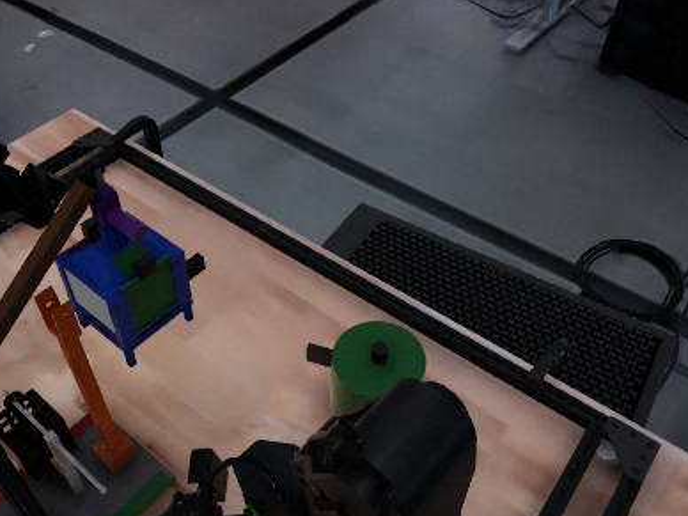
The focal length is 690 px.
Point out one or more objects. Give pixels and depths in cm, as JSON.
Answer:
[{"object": "green pane", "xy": [149, 293], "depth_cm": 63.0}, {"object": "lid", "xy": [373, 371], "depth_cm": 77.5}, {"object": "lantern", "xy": [96, 275], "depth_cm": 60.6}, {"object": "long orange stick", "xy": [96, 403], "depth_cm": 69.8}]

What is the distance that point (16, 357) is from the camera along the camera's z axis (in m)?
0.892

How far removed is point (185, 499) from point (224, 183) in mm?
1899

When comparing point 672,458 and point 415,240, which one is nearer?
point 672,458

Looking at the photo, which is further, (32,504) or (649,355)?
(649,355)

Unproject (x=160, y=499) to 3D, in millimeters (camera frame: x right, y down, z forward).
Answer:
(-204, 268, 770)

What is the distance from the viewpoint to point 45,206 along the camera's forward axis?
593 millimetres

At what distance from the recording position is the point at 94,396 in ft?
2.265

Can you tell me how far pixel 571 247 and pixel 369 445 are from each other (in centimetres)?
200.8

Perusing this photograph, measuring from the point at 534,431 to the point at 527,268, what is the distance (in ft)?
4.535

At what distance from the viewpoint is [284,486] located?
55.7cm

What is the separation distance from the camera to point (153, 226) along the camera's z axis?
1.065 m

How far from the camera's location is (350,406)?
0.783m

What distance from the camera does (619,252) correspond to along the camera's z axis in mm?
2230

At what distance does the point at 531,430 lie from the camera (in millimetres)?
844

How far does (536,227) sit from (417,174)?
452 millimetres

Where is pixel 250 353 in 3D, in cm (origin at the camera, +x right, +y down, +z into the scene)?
(-12.2, 12.5, 90.7)
